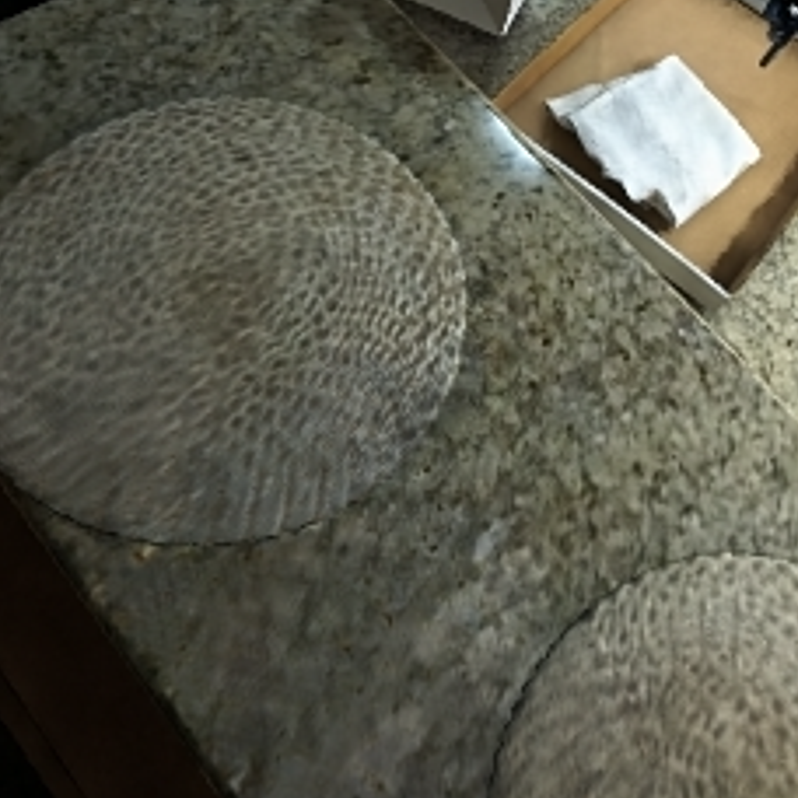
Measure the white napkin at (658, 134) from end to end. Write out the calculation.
True size ≈ 17.4 cm
Edges: (611, 80), (713, 197)
Size in pixels = √((713 - 611)² + (197 - 80)²) = 155 px
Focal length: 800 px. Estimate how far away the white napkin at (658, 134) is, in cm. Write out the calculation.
Distance = focal length · true size / size in pixels = 800 · 17.4 / 155 = 89.8 cm
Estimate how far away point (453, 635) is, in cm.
55.8
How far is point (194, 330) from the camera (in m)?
0.61
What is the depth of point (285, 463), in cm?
58.2
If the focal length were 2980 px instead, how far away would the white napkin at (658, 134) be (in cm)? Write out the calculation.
Distance = focal length · true size / size in pixels = 2980 · 17.4 / 155 = 334.5 cm
